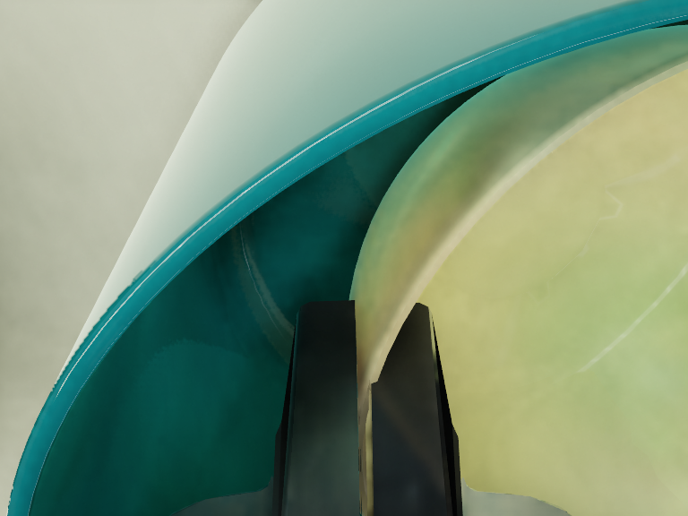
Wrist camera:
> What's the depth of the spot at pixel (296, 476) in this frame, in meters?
About 0.065m.
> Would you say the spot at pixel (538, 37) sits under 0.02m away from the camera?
No.
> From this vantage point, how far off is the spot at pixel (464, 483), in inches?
About 2.6in.
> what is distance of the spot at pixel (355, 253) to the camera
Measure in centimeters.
About 14.0cm.
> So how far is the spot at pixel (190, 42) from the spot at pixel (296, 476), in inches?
About 3.1in.
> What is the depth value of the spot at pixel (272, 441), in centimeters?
About 13.3cm.
